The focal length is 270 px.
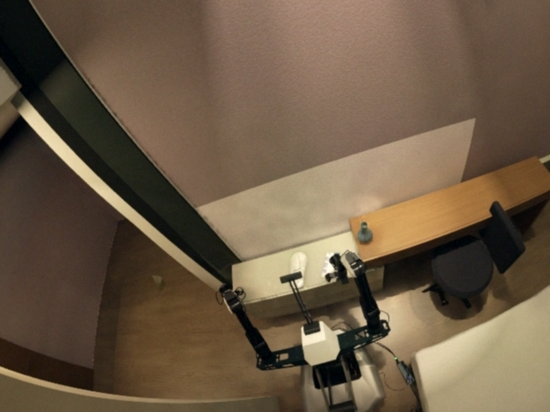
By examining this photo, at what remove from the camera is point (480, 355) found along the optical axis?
3.762ft

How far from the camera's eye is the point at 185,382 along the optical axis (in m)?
2.107

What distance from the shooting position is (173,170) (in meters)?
1.248

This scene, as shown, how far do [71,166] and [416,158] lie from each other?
1970 millimetres

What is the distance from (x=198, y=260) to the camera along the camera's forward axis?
6.760ft

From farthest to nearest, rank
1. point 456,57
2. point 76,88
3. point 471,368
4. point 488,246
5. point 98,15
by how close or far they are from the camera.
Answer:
point 488,246 > point 471,368 > point 456,57 > point 76,88 > point 98,15

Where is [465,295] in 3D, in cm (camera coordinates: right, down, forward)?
(127.4, 60.1, 138.5)

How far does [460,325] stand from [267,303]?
158.9 centimetres

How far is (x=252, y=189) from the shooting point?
1.424m

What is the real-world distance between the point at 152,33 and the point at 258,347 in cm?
159.4

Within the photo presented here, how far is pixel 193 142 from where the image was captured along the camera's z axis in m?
1.140

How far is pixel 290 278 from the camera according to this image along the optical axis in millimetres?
1242

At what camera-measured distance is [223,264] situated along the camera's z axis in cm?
210.5

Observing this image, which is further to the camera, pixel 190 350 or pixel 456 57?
pixel 190 350

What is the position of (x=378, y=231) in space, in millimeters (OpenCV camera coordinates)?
(665, 163, 1610)

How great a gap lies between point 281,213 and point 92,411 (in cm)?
139.6

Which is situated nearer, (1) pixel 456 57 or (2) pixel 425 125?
(1) pixel 456 57
